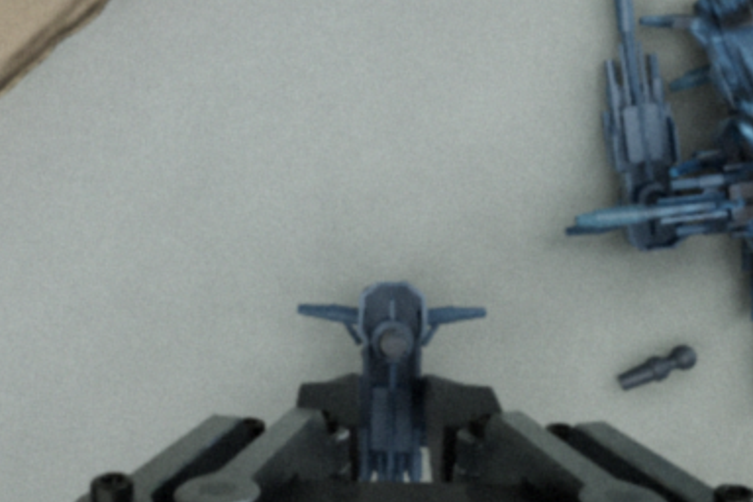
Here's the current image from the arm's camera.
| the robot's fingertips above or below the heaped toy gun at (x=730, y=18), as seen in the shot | below |
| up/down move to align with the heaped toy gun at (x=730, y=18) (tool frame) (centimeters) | up 9 |
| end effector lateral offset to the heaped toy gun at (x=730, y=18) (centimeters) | right 9 |
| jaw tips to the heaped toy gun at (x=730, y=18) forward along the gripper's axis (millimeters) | 22 |
